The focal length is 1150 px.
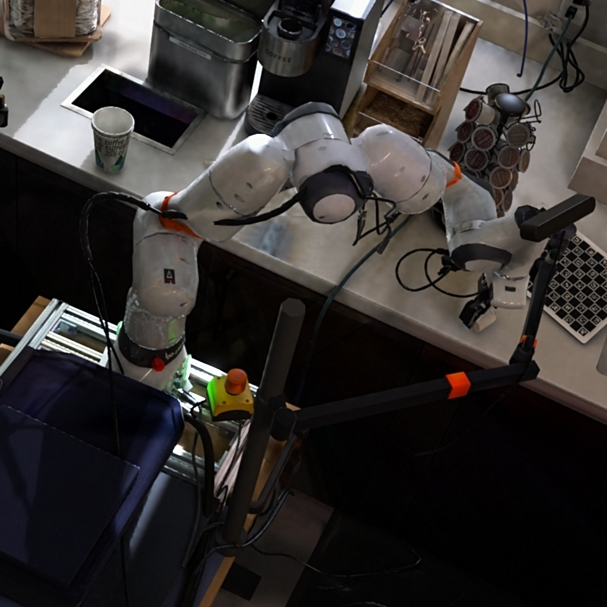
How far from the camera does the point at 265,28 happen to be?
2.436m

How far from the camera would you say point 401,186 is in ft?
6.167

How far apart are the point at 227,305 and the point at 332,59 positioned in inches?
23.44

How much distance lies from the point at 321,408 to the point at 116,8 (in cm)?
152.6

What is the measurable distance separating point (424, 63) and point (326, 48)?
222 millimetres

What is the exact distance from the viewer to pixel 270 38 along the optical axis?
2432 mm

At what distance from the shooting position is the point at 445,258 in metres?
2.217

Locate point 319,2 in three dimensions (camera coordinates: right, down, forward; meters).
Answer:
(0.034, -0.644, 2.469)

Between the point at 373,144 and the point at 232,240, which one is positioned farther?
the point at 232,240

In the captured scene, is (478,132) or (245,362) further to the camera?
(245,362)

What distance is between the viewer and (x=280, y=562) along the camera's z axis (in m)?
2.934

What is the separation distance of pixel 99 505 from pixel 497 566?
1.318 m

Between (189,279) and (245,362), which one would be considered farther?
(245,362)

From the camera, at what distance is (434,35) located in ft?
8.096

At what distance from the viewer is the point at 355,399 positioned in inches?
69.04

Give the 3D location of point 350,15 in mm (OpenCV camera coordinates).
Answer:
(99, -614, 2463)

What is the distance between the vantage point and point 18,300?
293.6 centimetres

